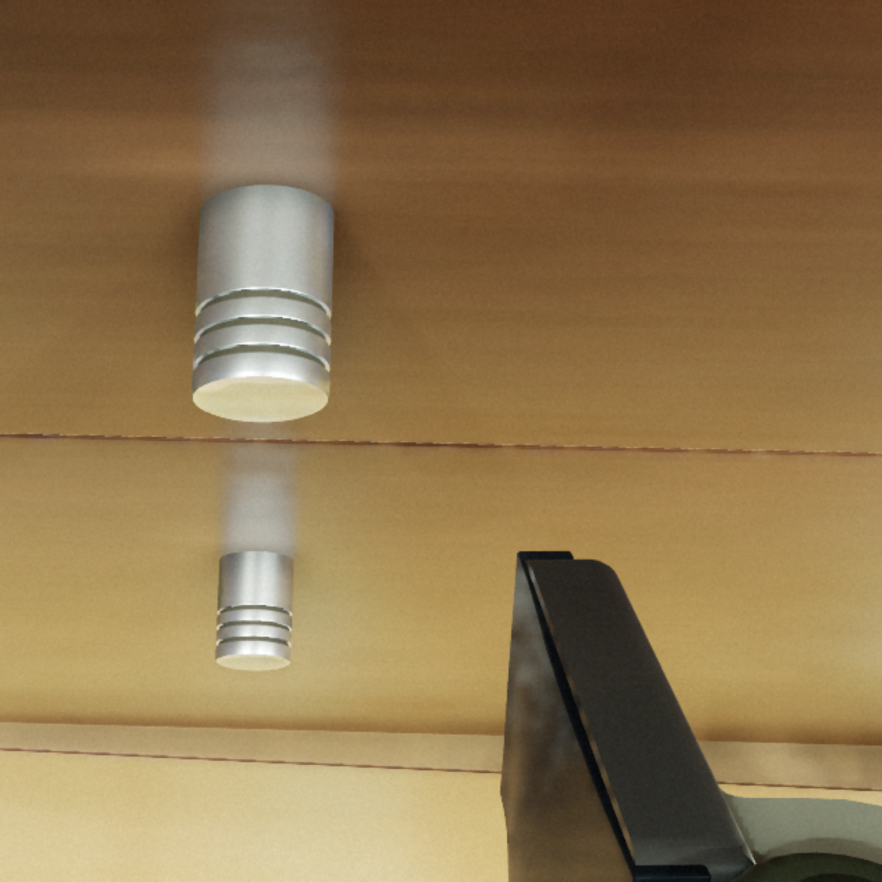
**Question:** What is the depth value of the spot at (291,324)?
**Answer:** It's roughly 0.135 m from the lens.

**Question:** Robot self-check: advance 0.1 m in gripper direction; still short of the spot at (496,305)?
**Answer:** No

**Question:** Is the spot at (496,305) found on the right side of the jaws from the camera's view?
**Answer:** Yes

**Question:** If you want to line up with the spot at (452,589), is it a left or a right move?
**Answer:** right

